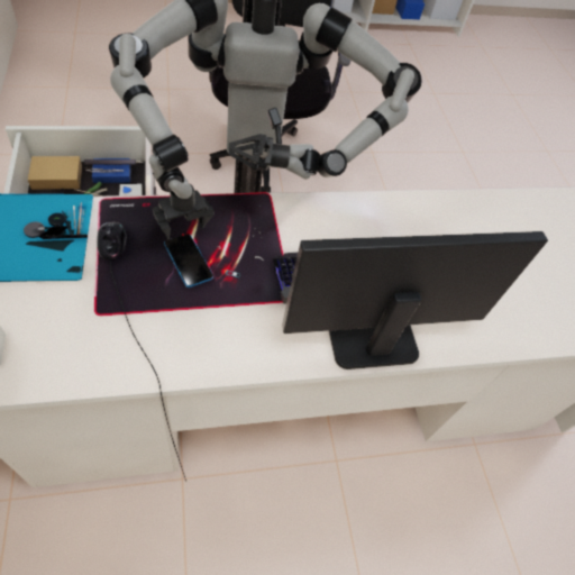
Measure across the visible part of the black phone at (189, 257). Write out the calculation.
Real span ≈ 7.6 cm
Opposite edges: (176, 265), (200, 252)
Span in pixels = √((200 − 176)² + (265 − 252)²) = 27 px
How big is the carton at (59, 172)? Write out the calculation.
Real span ≈ 15.6 cm
Opposite edges: (29, 172), (80, 172)
Span in pixels = 80 − 29 = 51 px
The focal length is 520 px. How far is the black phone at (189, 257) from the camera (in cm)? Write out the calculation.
Distance = focal length × real span ÷ span in pixels = 520 × 7.6 ÷ 27 = 146.4 cm
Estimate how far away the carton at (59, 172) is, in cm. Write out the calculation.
Distance = focal length × real span ÷ span in pixels = 520 × 15.6 ÷ 51 = 159.1 cm
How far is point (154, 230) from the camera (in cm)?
144.6
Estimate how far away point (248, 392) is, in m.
1.318
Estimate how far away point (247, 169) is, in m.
1.883
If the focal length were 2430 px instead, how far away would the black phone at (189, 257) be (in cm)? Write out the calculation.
Distance = focal length × real span ÷ span in pixels = 2430 × 7.6 ÷ 27 = 684.0 cm
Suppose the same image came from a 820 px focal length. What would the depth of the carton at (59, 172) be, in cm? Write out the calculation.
Distance = focal length × real span ÷ span in pixels = 820 × 15.6 ÷ 51 = 250.8 cm
